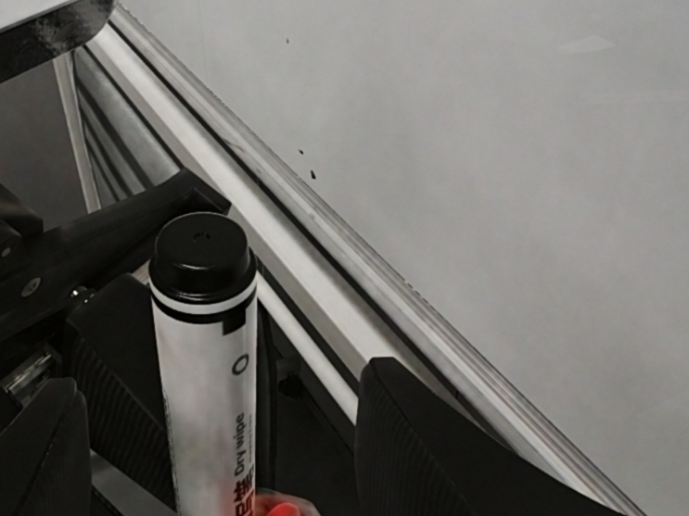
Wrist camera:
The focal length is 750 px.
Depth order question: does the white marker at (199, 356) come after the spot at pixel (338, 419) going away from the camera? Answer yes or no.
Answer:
No
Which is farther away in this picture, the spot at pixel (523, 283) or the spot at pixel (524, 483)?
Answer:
The spot at pixel (523, 283)
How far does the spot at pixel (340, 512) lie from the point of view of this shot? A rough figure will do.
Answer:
110 cm
